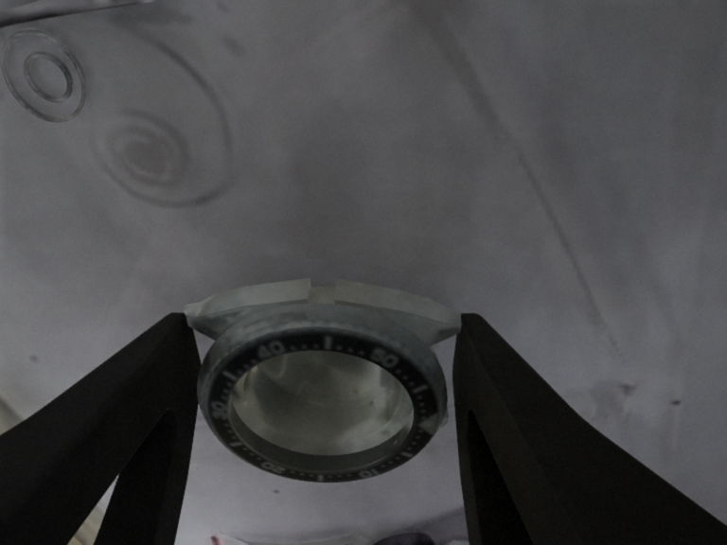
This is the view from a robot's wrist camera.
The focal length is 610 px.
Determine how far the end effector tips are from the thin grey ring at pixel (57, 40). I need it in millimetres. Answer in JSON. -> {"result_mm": 61}
